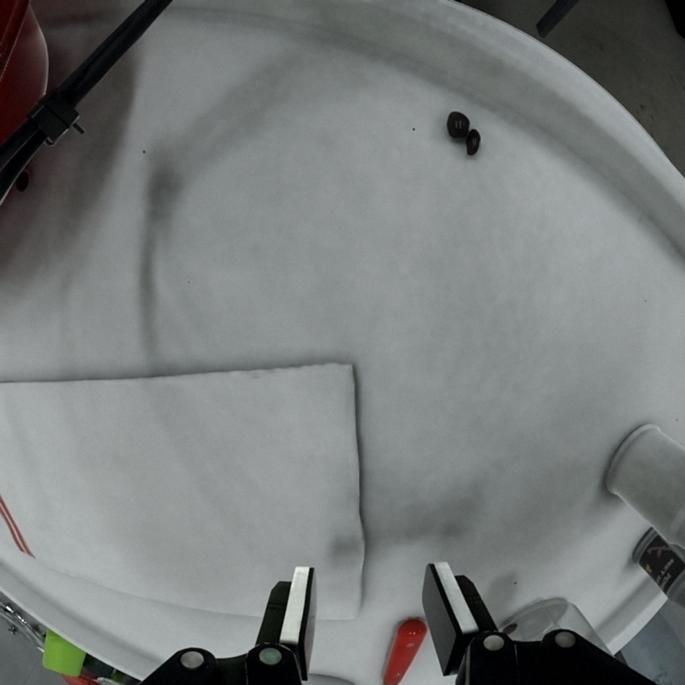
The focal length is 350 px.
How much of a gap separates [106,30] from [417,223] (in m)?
0.163

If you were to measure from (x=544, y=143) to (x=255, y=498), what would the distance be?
0.173 m

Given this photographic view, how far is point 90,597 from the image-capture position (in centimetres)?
15.9

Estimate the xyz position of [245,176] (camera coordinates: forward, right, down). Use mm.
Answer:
(101, -32, -54)

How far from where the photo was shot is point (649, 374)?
0.117 metres

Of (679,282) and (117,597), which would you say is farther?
(117,597)

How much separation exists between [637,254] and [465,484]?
12.1 centimetres

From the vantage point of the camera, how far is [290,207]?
0.340 feet

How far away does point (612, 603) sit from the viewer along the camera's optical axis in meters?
0.164

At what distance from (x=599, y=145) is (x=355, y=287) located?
0.333 feet

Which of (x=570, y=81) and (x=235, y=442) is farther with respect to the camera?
(x=235, y=442)

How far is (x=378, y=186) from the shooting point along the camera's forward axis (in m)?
0.102

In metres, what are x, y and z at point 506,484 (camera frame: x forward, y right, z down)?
(0.128, 0.070, 0.060)

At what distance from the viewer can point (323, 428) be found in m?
0.116

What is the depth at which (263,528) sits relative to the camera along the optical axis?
0.128 meters

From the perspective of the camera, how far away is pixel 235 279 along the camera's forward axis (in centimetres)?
10.9

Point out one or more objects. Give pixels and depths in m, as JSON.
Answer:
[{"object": "coffee bean", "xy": [458, 128], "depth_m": 0.092}, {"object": "white salt shaker", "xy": [645, 461], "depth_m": 0.106}, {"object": "red handled utensil", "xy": [405, 645], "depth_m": 0.142}]

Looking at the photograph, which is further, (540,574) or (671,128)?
(671,128)
